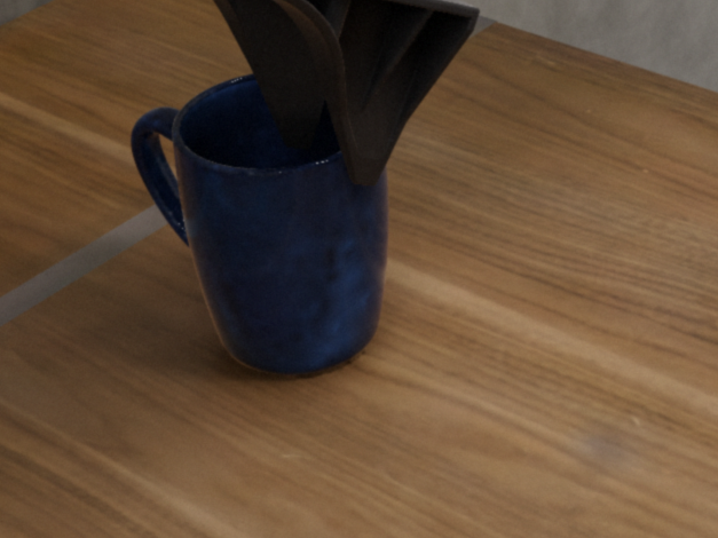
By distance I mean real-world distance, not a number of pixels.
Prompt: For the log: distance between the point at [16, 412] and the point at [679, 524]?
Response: 27.6 cm

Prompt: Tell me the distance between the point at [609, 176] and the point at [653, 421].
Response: 18.9 cm

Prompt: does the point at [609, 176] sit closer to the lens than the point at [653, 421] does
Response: nope

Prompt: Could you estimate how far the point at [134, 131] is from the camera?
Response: 83.6 cm

